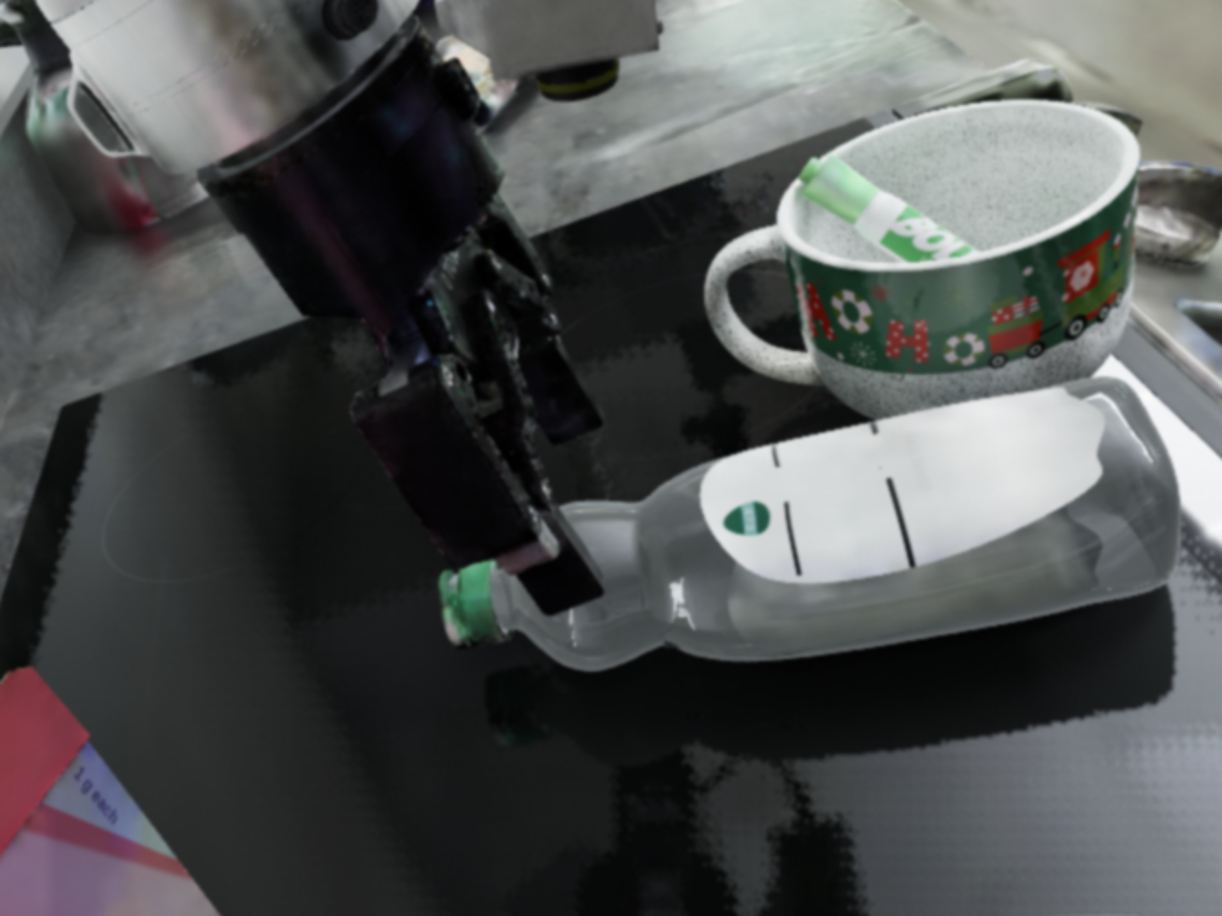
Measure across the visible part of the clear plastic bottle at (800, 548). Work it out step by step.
Real size ≈ 21.5 cm
Edges: (494, 610), (1176, 474)
Size in the image = √((1176 - 494)² + (610 - 474)²) = 695 px
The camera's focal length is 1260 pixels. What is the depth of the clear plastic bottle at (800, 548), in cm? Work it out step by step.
Distance from the camera = focal length · real size / size in the image = 1260 · 21.5 / 695 = 39.0 cm
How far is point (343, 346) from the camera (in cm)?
72.4
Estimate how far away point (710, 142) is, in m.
0.776
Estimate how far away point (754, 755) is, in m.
0.406
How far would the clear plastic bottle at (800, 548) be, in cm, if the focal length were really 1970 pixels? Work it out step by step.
Distance from the camera = focal length · real size / size in the image = 1970 · 21.5 / 695 = 60.9 cm
